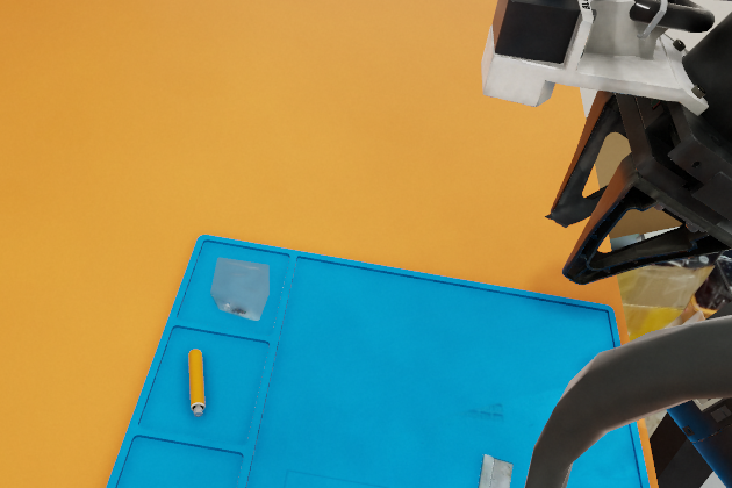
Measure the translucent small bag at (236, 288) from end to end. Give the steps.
True size ~ 3.9 cm
Opposite edges: (211, 284), (269, 294)
Apparent size = sqrt((269 - 211)**2 + (294 - 284)**2) = 59 px
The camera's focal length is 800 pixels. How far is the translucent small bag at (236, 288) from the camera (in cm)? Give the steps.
Depth = focal length * true size / apparent size = 800 * 3.9 / 59 = 52.9 cm
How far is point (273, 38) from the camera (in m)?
0.80
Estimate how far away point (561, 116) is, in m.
0.76
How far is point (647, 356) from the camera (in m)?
0.10
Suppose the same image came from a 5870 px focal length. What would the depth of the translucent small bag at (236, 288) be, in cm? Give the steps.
Depth = focal length * true size / apparent size = 5870 * 3.9 / 59 = 388.0 cm
